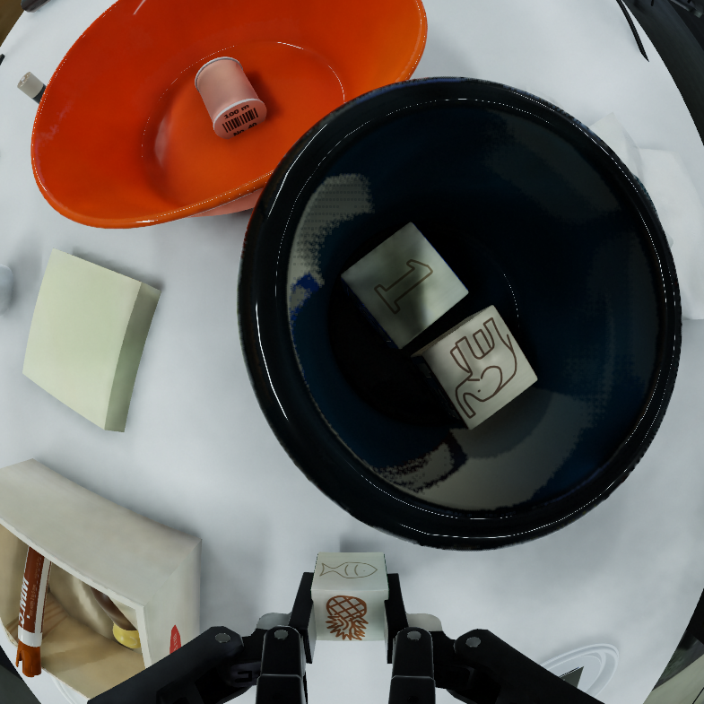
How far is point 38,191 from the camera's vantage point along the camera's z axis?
156 mm

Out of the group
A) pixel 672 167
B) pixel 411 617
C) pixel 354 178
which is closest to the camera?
pixel 354 178

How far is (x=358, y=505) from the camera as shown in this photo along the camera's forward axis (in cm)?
5.9

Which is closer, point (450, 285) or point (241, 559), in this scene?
point (450, 285)

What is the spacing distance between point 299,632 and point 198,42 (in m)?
0.29

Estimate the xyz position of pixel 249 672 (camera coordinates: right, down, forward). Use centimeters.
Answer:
(-3.3, 10.2, 7.6)

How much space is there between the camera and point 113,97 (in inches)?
4.82

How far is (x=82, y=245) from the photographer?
0.509 feet

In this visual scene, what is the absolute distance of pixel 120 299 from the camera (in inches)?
5.62

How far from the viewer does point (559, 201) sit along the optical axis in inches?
3.16

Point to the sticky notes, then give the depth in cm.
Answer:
(79, 320), 14.3 cm

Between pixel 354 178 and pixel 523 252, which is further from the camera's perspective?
pixel 523 252

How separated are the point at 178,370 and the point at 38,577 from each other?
167 mm

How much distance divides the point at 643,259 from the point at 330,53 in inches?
7.17

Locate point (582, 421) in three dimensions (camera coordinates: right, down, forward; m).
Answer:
(0.060, 0.019, 0.077)

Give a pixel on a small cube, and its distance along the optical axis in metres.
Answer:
[349, 616], 0.110 metres

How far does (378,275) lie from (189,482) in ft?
0.44

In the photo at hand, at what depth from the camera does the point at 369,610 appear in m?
0.11

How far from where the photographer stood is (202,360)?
15.4cm

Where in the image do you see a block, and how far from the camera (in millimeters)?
[403, 292], 106 millimeters
